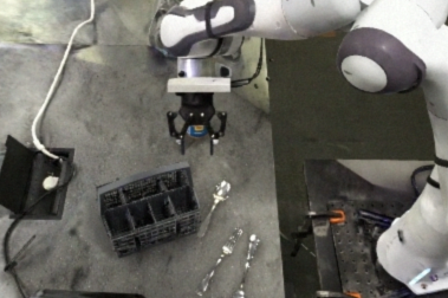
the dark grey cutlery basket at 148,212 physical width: 0.8 ft.
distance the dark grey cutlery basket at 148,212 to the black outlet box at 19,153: 1.3 ft.
